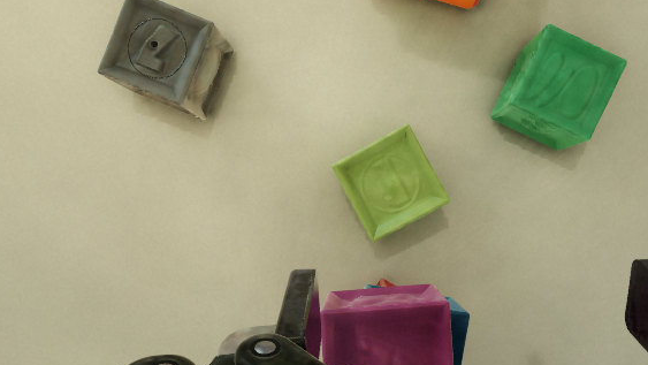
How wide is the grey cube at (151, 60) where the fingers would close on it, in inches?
I'd estimate 3.0 in.
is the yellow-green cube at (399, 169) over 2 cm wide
yes
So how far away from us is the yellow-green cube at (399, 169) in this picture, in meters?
It's about 0.343 m away.
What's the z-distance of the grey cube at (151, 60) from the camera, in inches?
Depth: 13.4 in.
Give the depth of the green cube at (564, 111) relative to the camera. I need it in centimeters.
Approximately 34.2 cm.
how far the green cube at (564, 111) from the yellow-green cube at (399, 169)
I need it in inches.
I'd say 4.2 in.
